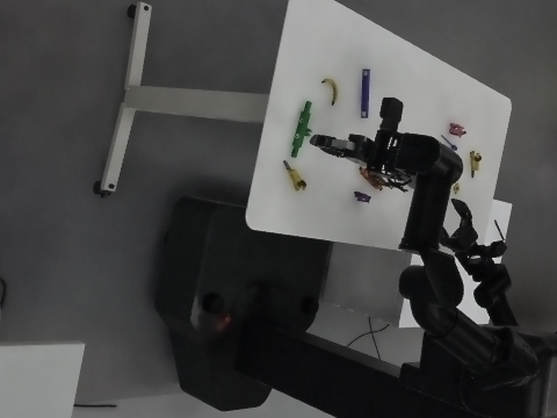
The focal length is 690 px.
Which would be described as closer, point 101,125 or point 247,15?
point 101,125

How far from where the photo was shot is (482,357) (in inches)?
58.16

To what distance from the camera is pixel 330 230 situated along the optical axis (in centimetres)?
186.1

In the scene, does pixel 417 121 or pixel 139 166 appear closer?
pixel 417 121

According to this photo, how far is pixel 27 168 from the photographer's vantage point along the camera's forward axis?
6.768 feet

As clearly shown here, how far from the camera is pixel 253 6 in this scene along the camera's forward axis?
2585 mm

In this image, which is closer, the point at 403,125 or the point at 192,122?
the point at 403,125

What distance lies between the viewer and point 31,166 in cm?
207.2

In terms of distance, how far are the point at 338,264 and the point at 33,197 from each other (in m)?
1.426

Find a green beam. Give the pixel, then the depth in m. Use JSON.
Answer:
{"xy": [304, 124], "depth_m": 1.699}

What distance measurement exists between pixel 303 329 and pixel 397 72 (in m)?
1.065

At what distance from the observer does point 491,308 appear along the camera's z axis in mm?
2165

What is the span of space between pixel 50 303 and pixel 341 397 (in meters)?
0.937

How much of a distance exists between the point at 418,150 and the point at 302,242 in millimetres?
1154

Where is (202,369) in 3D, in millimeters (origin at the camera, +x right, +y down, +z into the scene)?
(-250, 530, 2304)

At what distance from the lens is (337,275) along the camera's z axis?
3073 mm

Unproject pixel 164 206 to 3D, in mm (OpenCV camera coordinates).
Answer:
(-396, -10, 2429)

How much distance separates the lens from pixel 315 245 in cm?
255.2
